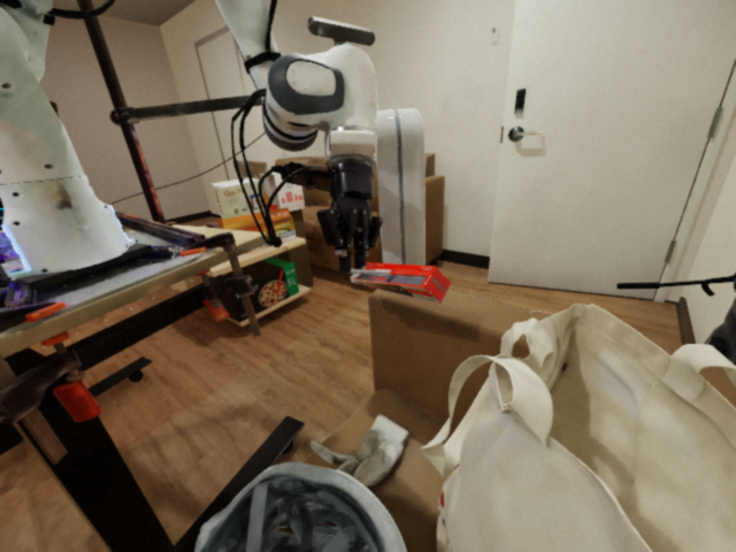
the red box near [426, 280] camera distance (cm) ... 41.4
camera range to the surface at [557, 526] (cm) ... 19.3
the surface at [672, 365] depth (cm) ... 29.0
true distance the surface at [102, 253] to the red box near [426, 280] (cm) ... 55.4
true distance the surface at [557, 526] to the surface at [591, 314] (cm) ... 26.5
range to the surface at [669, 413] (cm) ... 29.9
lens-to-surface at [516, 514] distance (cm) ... 21.5
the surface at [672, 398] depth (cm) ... 29.9
